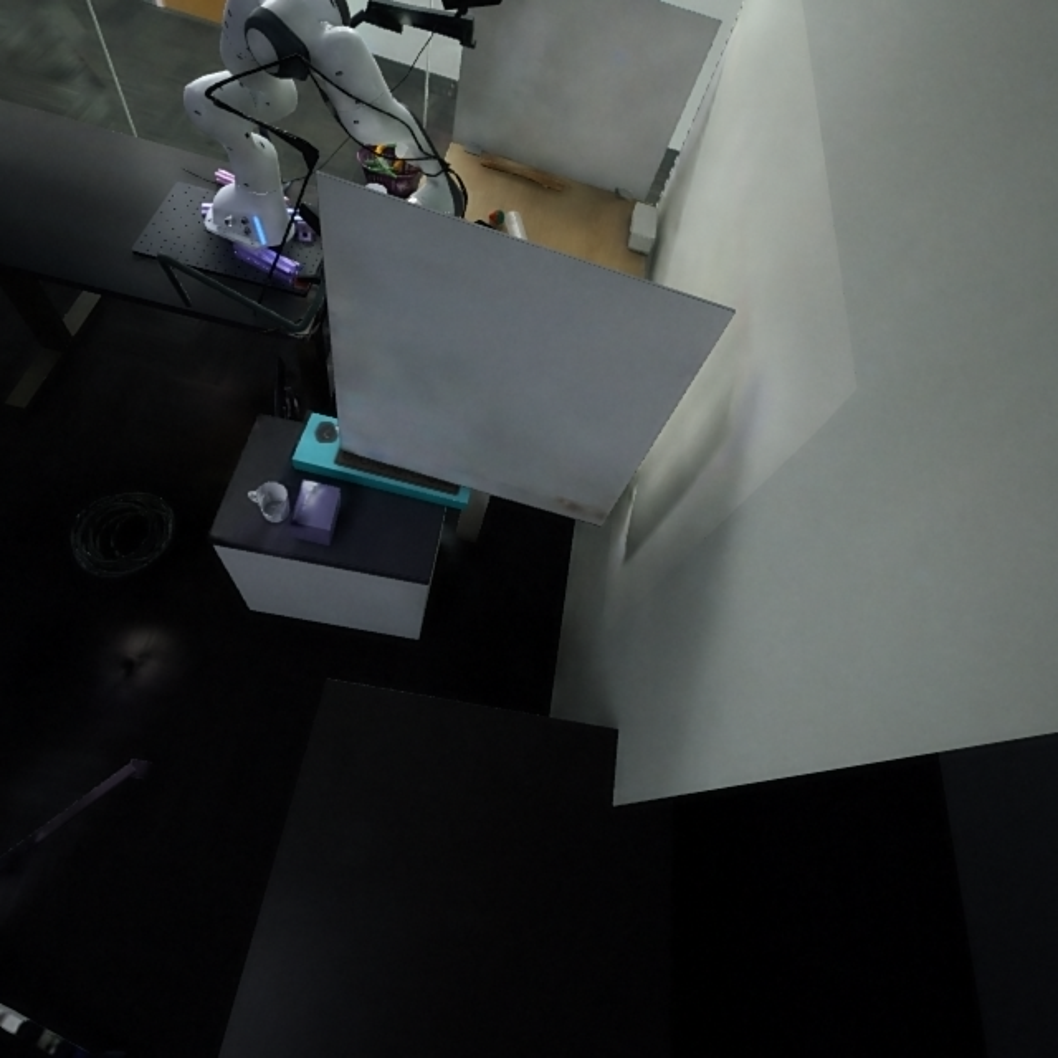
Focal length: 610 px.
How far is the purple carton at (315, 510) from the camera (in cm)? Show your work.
Physical size: about 14.3 cm
Opposite edges: (308, 540), (322, 484)
Size in pixels = sqrt((322 - 308)^2 + (540 - 484)^2) = 58 px
Distance from the camera = focal length * physical size / size in pixels = 610 * 14.3 / 58 = 150.4 cm
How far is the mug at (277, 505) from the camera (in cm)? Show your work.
Physical size: about 9.8 cm
Opposite edges: (261, 485), (287, 517)
Size in pixels = sqrt((287 - 261)^2 + (517 - 485)^2) = 41 px
Distance from the camera = focal length * physical size / size in pixels = 610 * 9.8 / 41 = 145.8 cm
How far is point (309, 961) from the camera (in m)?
1.03
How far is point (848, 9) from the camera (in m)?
1.03
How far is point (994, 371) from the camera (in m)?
0.55
